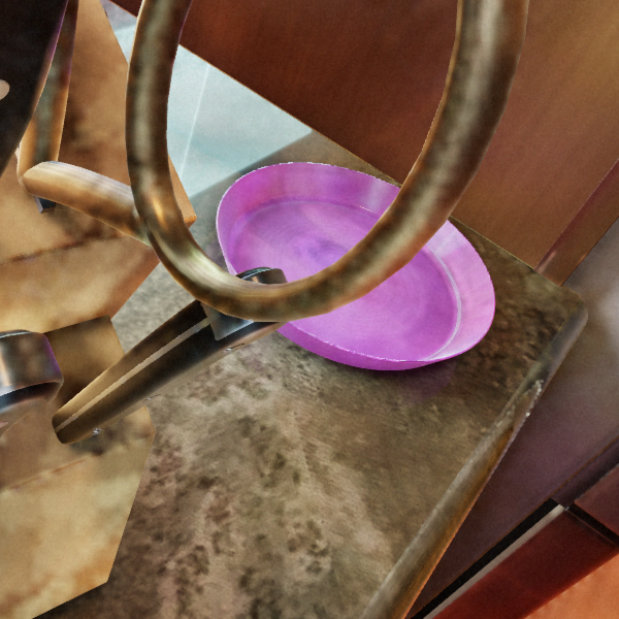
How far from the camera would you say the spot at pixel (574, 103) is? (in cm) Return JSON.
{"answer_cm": 50.7}
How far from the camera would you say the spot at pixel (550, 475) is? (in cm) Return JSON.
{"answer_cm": 68.1}
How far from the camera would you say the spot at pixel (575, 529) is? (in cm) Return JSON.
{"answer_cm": 69.4}
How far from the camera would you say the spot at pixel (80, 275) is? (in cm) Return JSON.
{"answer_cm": 17.0}
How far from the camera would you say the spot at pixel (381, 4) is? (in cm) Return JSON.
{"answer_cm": 54.1}
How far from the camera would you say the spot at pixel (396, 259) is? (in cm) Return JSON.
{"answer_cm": 7.9}
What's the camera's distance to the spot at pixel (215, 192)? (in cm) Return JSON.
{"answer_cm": 50.6}
